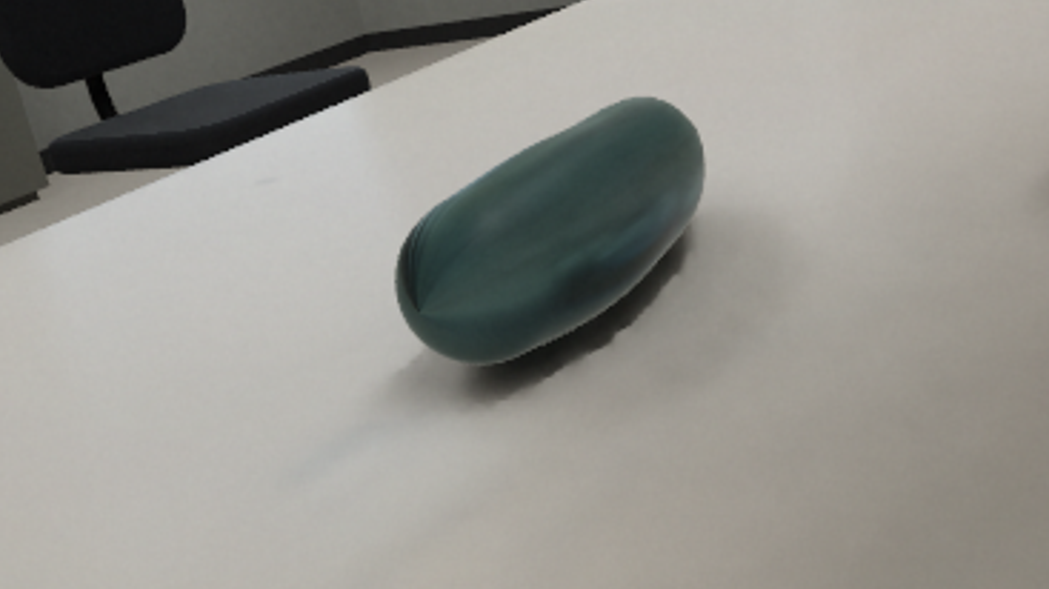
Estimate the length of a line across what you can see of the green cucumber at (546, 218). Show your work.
Real size ≈ 2.1 cm
Edge pixels: (510, 157), (602, 311)
Apparent size = √((602 - 510)² + (311 - 157)²) = 179 px
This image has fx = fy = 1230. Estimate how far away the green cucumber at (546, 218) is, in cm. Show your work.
Distance from the camera = focal length · real size / apparent size = 1230 · 2.1 / 179 = 14.4 cm
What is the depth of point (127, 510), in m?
0.13
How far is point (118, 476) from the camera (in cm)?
14.1
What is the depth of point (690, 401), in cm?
12.8
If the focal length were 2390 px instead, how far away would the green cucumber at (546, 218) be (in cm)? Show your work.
Distance from the camera = focal length · real size / apparent size = 2390 · 2.1 / 179 = 28.0 cm
